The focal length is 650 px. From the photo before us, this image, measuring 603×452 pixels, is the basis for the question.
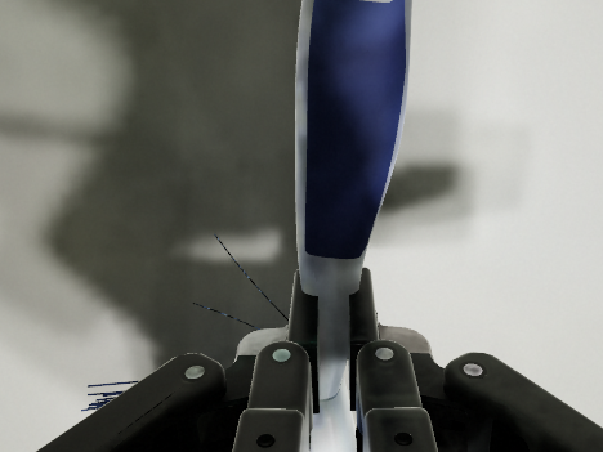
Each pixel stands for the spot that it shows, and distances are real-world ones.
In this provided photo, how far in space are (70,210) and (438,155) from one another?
130mm

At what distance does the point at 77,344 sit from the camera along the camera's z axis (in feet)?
0.836

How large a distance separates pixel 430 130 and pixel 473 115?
15 millimetres

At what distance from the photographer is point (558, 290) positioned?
241 mm

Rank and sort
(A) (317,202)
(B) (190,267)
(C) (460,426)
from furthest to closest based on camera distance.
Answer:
1. (B) (190,267)
2. (A) (317,202)
3. (C) (460,426)

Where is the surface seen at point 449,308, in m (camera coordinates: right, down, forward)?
(0.056, 0.031, 0.245)

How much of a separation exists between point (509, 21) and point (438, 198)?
0.063 meters

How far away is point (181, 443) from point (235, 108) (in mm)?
112

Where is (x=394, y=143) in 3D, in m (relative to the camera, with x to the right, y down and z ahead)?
(0.022, -0.020, 0.152)

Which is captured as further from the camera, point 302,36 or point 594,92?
point 594,92

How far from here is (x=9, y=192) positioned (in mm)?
229

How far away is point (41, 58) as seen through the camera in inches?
8.26

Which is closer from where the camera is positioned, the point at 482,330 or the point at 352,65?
the point at 352,65

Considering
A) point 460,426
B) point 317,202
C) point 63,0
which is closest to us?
point 460,426

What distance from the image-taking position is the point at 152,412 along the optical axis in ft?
0.426

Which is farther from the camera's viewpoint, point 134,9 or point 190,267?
point 190,267

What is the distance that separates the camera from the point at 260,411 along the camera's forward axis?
12.2cm

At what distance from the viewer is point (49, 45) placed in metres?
0.208

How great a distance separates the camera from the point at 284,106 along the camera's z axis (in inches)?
8.43

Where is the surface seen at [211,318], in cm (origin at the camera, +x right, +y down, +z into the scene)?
(-3.4, 3.5, 24.9)

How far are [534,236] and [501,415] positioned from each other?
0.387 feet

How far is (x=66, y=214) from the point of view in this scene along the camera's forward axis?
0.232 metres

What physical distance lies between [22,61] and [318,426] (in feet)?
0.481
